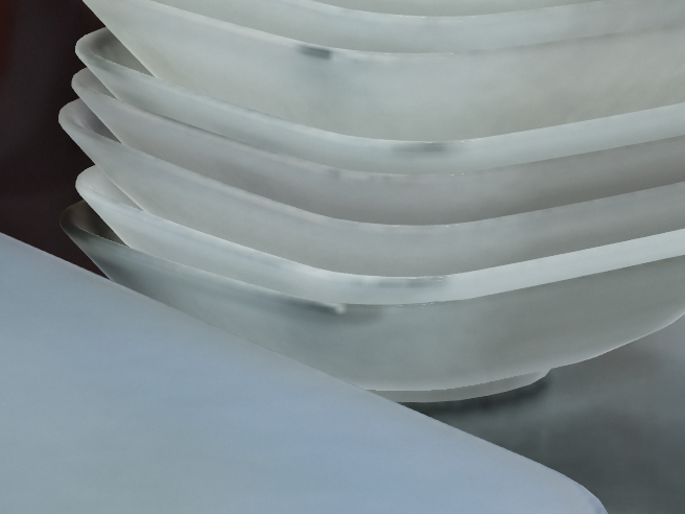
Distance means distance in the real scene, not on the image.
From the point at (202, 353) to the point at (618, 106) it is 11 cm.
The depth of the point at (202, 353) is 92 cm.
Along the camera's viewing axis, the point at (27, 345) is 92 cm out.
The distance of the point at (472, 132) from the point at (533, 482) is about 11 cm.
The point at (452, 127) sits 91 cm from the camera.
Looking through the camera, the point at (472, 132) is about 92 cm away.
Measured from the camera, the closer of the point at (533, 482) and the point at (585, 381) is the point at (533, 482).
